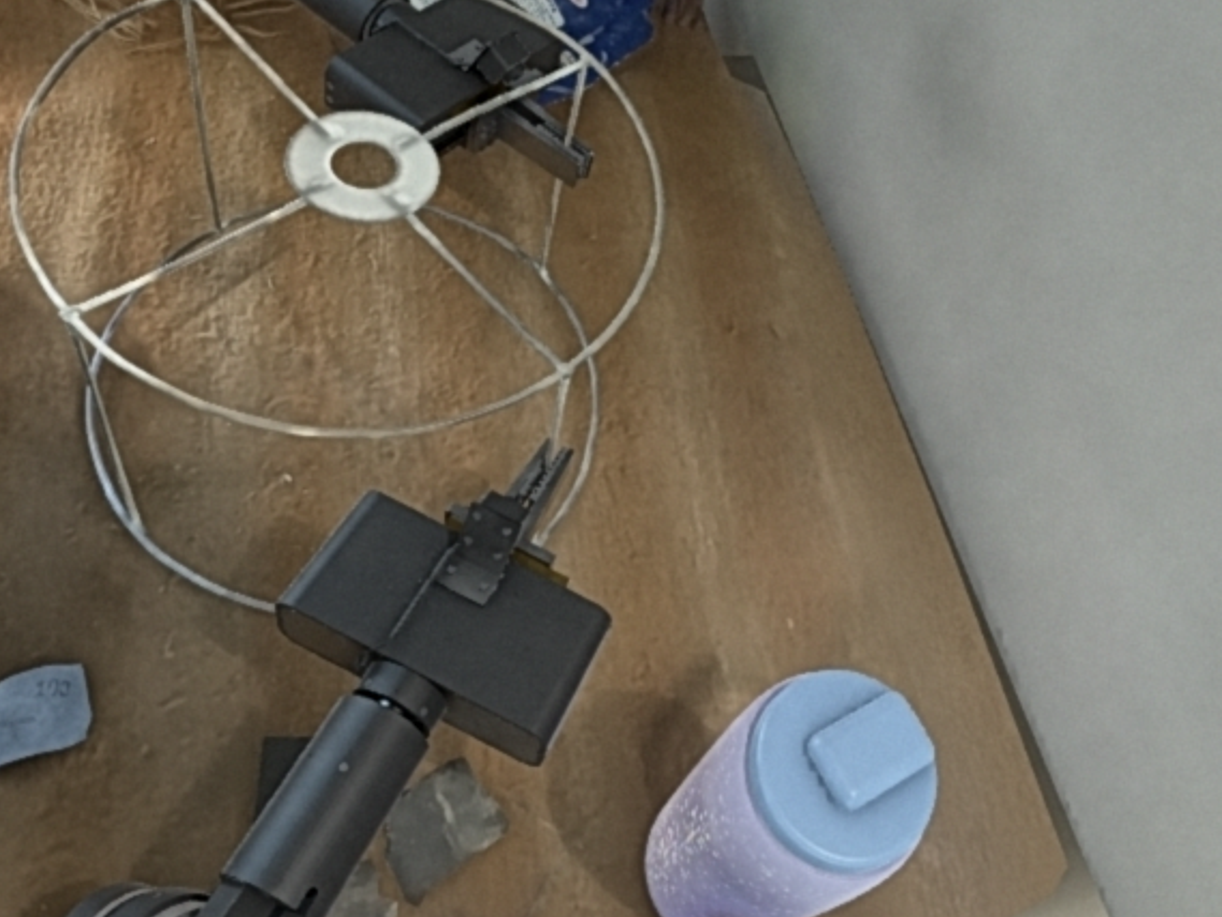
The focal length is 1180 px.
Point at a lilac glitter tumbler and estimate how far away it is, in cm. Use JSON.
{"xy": [709, 900], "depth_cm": 57.2}
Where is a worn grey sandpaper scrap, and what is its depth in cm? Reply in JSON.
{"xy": [445, 832], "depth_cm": 65.5}
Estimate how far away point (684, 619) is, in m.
0.769
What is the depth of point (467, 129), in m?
0.761
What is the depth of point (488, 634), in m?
0.572
